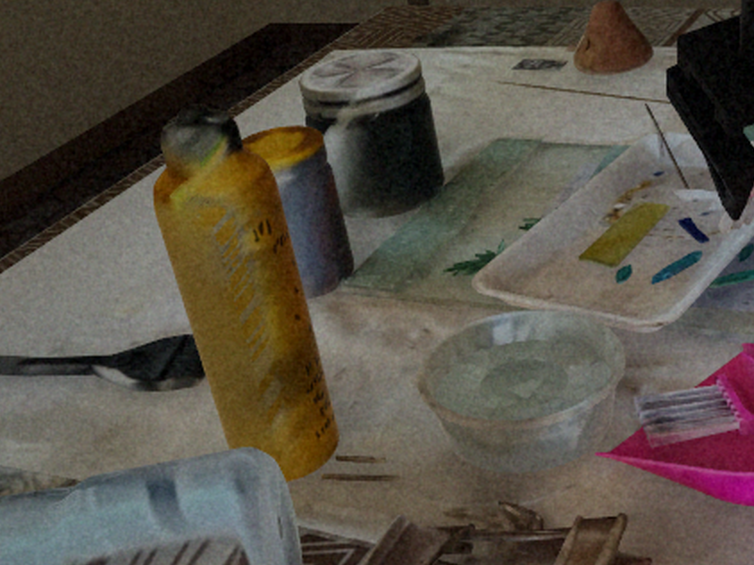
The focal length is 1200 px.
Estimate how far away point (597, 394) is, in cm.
63.6
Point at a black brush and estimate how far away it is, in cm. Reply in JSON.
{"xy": [181, 371], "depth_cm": 77.1}
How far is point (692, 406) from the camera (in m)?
0.665
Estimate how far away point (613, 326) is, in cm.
75.7
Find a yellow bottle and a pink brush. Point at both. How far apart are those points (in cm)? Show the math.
Yellow bottle: pixel (276, 390), depth ≈ 64.0 cm
Pink brush: pixel (706, 412), depth ≈ 65.9 cm
Gap in the image plane ≈ 23.4 cm
Depth gap = 65.9 - 64.0 = 1.9 cm
Straight-line distance = √(gap in the image plane² + depth gap²) = √(23.4² + 1.9²) = 23.5 cm
